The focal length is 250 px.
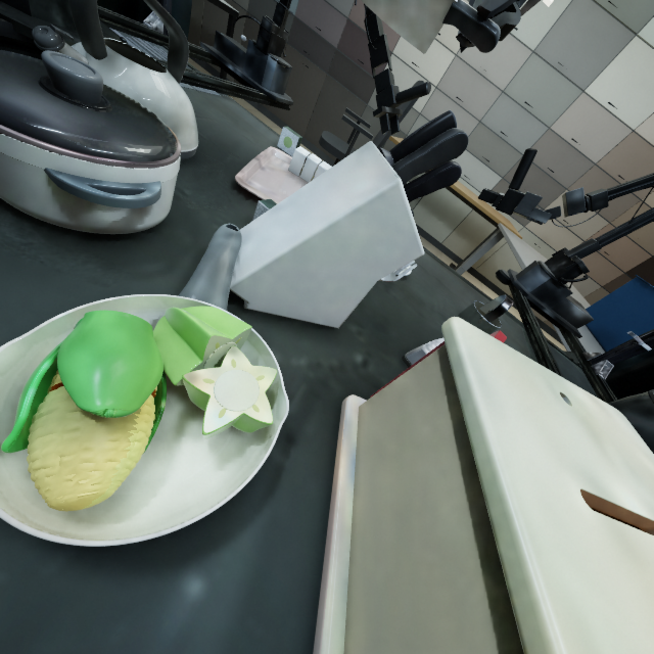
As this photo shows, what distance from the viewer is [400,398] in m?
0.153

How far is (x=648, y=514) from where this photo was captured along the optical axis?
0.338 ft

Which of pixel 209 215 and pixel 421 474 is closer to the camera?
pixel 421 474

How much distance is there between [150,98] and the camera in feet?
0.831

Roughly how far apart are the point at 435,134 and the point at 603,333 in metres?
1.354

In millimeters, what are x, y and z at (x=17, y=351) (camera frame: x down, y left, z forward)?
(10, 129, 106)

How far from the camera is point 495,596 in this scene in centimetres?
7.3

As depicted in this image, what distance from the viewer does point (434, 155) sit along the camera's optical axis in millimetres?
174

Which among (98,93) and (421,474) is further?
(98,93)

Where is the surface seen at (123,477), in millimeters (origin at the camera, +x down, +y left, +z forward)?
(58, 79, 98)

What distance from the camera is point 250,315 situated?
21.3 cm

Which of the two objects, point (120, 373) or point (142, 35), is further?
point (142, 35)

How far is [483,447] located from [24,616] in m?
0.166

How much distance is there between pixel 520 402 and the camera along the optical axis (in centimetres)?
11.0

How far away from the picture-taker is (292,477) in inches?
5.98

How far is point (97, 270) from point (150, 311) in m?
0.062

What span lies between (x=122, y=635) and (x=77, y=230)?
0.225m
